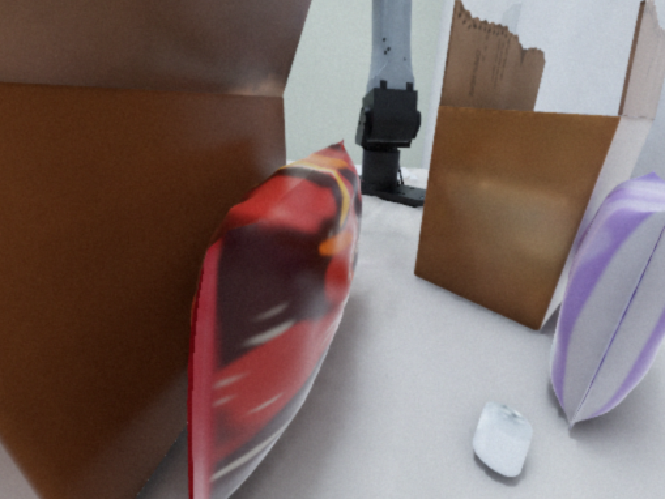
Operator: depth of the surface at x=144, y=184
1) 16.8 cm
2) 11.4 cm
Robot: 2)
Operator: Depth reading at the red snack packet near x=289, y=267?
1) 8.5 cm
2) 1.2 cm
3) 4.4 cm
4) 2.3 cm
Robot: 1)
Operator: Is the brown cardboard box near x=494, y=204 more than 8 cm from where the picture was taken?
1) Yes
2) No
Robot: 1)
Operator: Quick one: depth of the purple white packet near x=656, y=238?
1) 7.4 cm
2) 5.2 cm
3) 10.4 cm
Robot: 3)
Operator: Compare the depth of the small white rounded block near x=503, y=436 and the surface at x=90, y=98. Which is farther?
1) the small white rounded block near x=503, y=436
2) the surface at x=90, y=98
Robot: 1)
